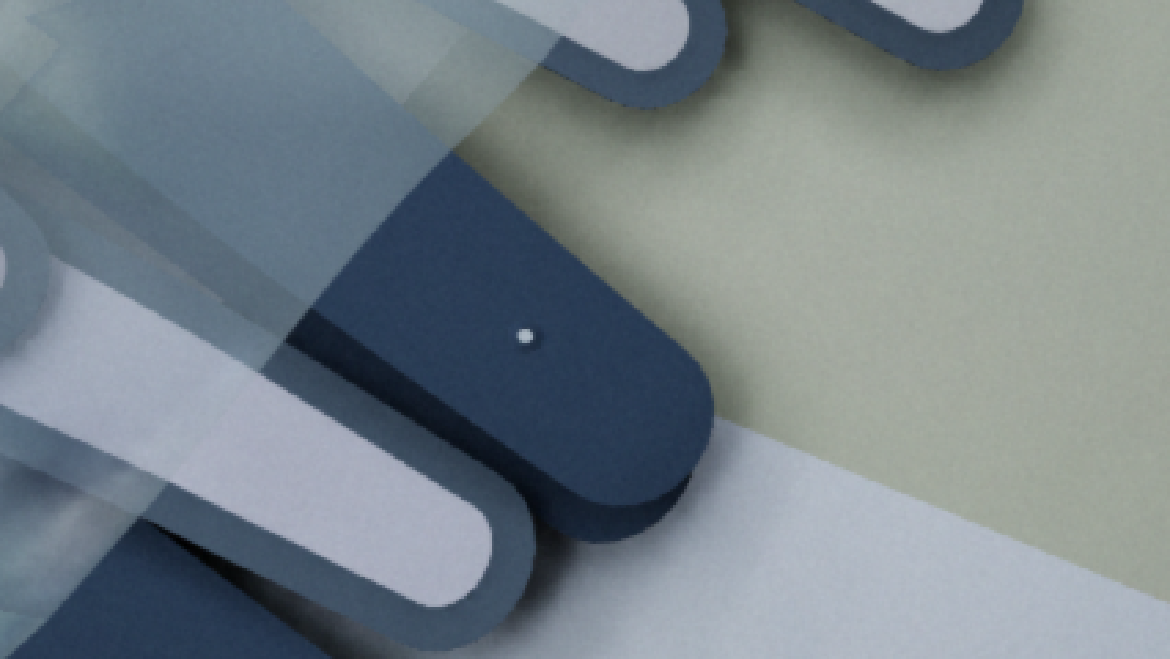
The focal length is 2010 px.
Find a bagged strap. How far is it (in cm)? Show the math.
Pixel: (490, 319)
Opposite edges: (471, 422), (597, 274)
Span in the image = √((597 − 471)² + (422 − 274)²) = 194 px
Physical span ≈ 3.4 cm
Depth = focal length × physical span ÷ span in the image = 2010 × 3.4 ÷ 194 = 35.2 cm
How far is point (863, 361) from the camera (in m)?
0.35
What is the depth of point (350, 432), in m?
0.33
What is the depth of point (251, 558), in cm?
32.4
